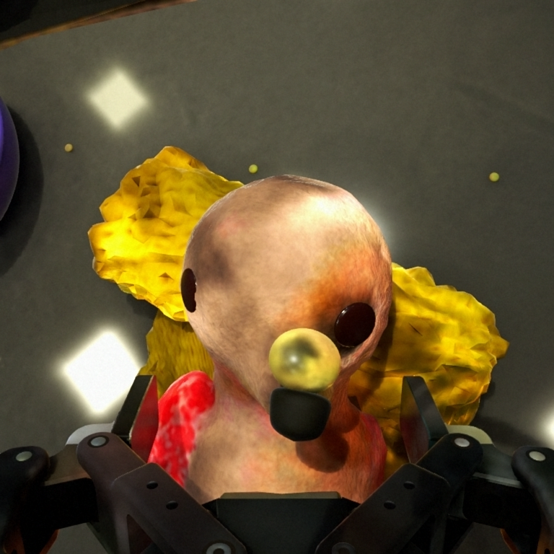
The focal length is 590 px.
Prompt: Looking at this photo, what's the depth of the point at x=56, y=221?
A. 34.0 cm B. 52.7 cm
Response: A

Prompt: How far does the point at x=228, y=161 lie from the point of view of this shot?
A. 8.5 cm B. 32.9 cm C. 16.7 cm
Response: B

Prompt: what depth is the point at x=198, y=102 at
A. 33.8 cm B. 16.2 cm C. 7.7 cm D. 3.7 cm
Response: A

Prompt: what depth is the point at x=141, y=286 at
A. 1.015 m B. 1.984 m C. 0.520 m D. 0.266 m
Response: D

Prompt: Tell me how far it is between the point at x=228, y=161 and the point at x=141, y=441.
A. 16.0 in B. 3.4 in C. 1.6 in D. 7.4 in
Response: D

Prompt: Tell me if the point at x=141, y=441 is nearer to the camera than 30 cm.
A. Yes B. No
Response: A

